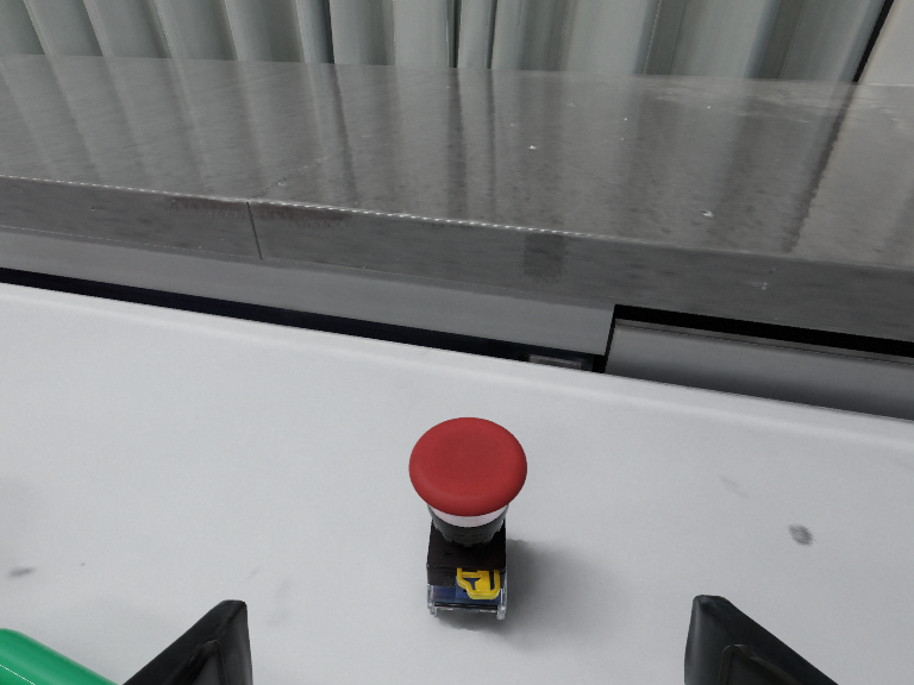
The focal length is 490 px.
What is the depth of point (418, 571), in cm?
20.0
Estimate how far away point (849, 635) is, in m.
0.18
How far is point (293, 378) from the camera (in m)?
0.30
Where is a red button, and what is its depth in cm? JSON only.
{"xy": [468, 504], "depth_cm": 14.1}
